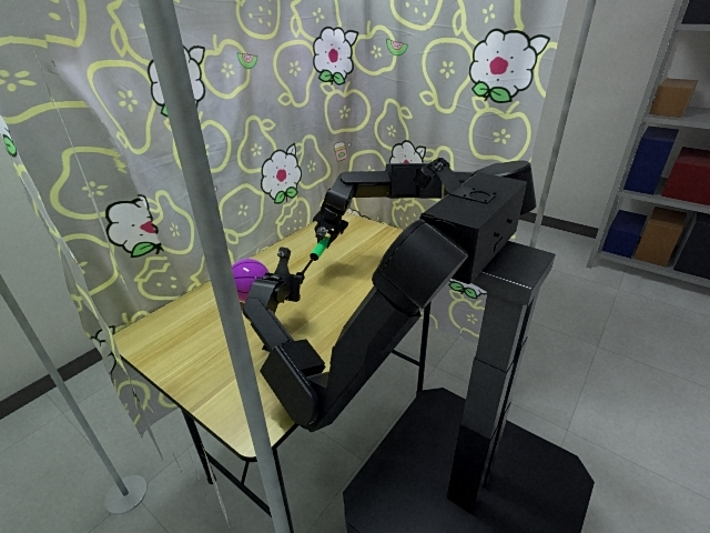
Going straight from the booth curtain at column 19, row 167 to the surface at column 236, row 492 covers 1.26 metres.
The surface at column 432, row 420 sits 1.46 metres from the camera.
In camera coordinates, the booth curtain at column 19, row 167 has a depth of 0.81 metres.
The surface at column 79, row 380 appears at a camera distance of 1.98 metres.
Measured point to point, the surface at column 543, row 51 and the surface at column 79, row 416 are 1.69 metres apart.
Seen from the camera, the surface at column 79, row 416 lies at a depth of 1.26 metres.
